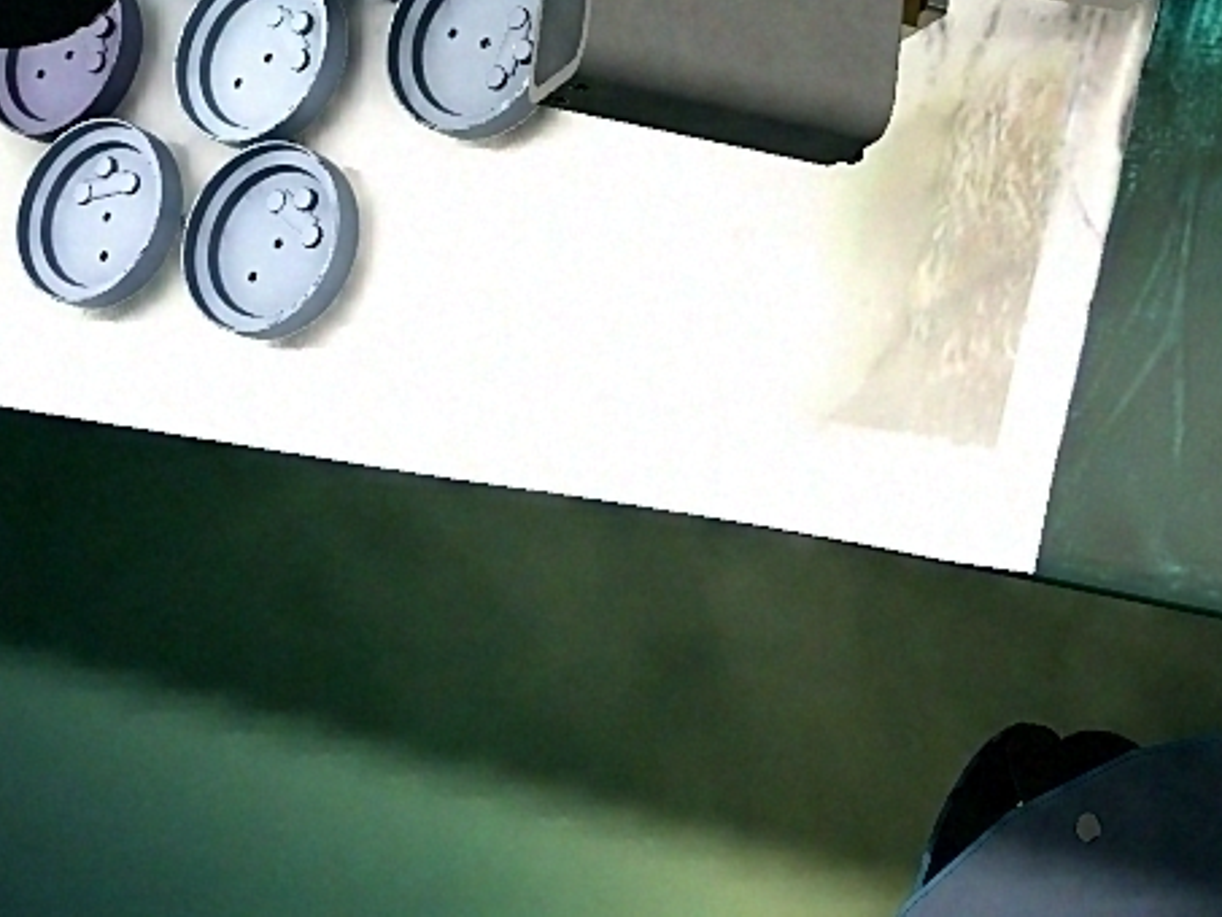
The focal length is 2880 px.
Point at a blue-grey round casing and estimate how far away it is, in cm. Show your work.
Position in the image: (68, 206)
Endpoints: (56, 300), (142, 129)
Apparent size = sqrt((142 - 56)^2 + (300 - 129)^2) = 191 px
Actual size ≈ 6.5 cm
Depth = focal length * actual size / apparent size = 2880 * 6.5 / 191 = 98.0 cm
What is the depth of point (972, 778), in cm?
140.3
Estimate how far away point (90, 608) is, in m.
1.930
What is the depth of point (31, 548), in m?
1.969
